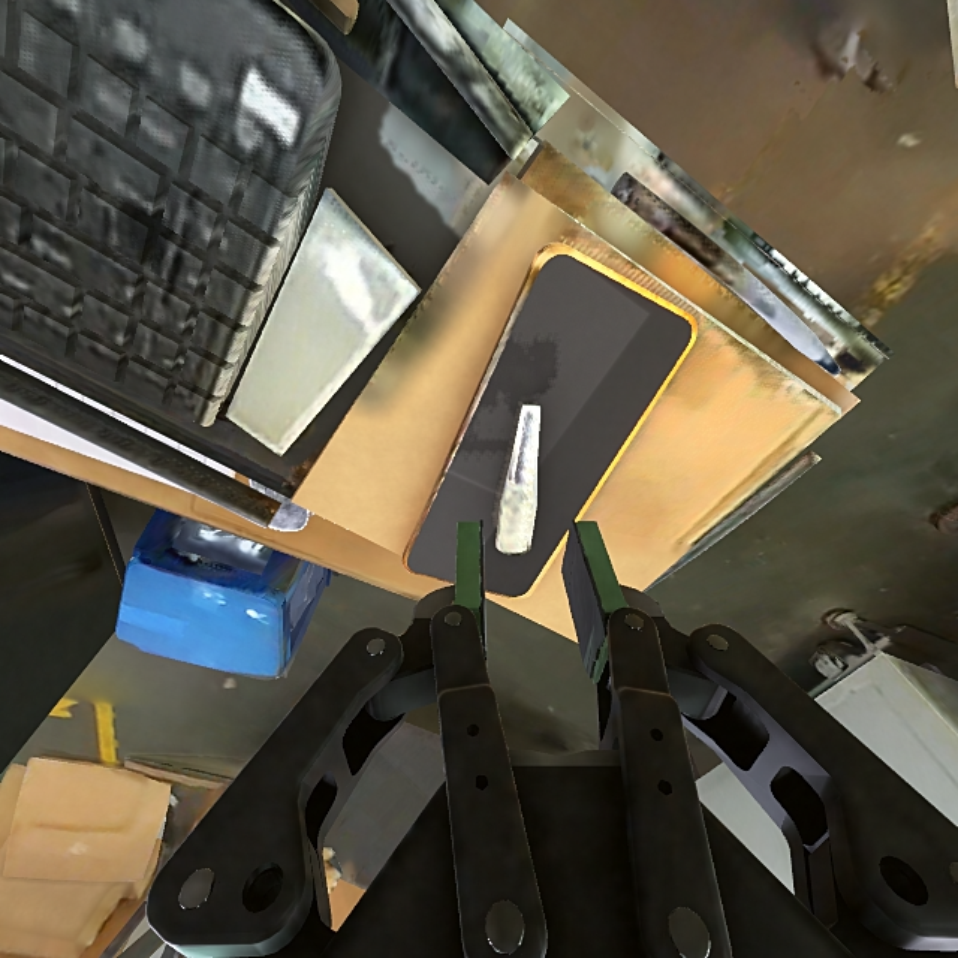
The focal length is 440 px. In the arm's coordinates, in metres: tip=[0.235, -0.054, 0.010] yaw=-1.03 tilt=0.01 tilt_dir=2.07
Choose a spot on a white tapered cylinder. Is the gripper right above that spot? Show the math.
White tapered cylinder: at (517, 482)
Spot straight below the gripper: (514, 463)
Gap right in the image: about 0.002 m
Gap up in the image: about -0.008 m
Image right, in the arm's axes = (cos(yaw), sin(yaw)) = (cos(-1.03), sin(-1.03)) = (0.515, -0.857)
Image up, in the arm's axes = (-sin(yaw), cos(yaw)) = (0.857, 0.515)
Move = gap right * image right + gap up * image up = 0.002 * (0.515, -0.857) + (-0.008) * (0.857, 0.515) = (-0.006, -0.006) m
Target = tip + move = (0.235, -0.054) + (-0.006, -0.006) = (0.229, -0.060) m
Distance to move = sqrt((-0.006)^2 + (-0.006)^2) = 0.008 m
Lined up (within 0.02 m)? 0.008 < 0.02, so yes
